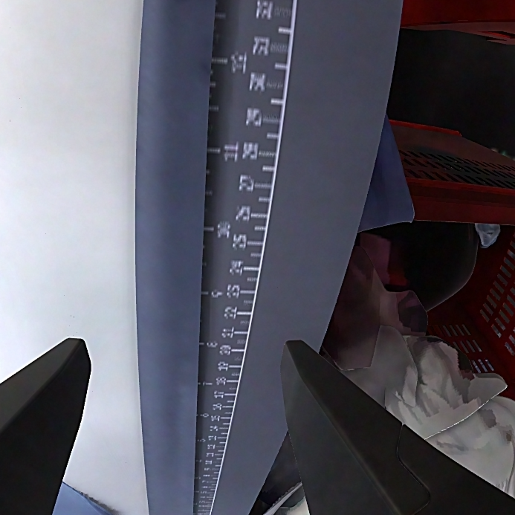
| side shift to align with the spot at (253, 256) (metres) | 0.020 right |
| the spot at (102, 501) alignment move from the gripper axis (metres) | 0.074 left, 0.227 down |
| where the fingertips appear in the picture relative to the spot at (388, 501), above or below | above |
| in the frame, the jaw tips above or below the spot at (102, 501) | above |
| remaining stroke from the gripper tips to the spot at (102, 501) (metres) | 0.042 |
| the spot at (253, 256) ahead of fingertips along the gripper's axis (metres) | 0.044 |
